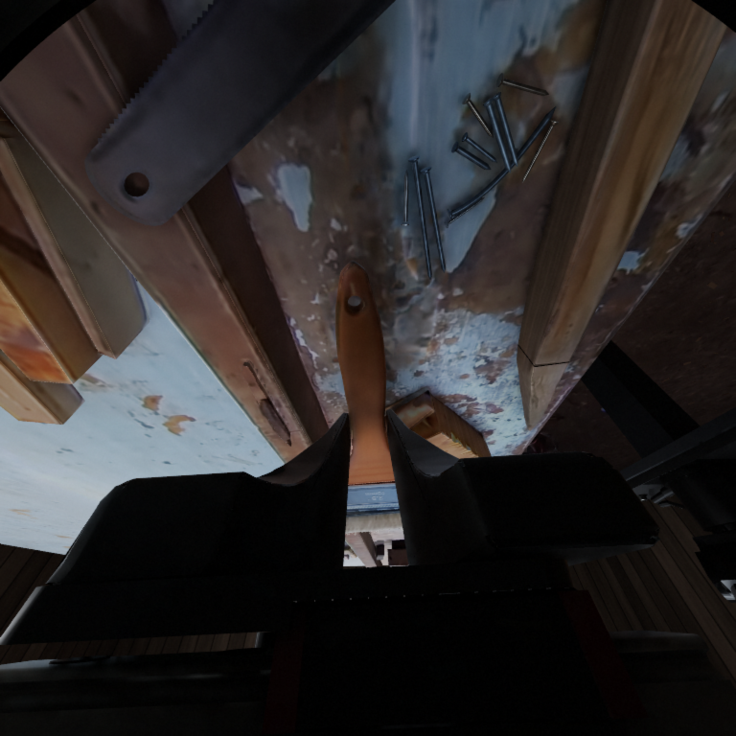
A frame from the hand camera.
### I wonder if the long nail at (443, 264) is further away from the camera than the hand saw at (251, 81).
yes

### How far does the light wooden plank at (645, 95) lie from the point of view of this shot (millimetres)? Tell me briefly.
About 81mm from the camera.

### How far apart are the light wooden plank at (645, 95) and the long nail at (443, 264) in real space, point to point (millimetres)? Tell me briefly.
The distance is about 83mm.

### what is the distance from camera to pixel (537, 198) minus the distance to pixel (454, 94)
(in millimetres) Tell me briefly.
Just about 25mm.

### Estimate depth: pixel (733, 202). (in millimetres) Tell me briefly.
That's 805mm.

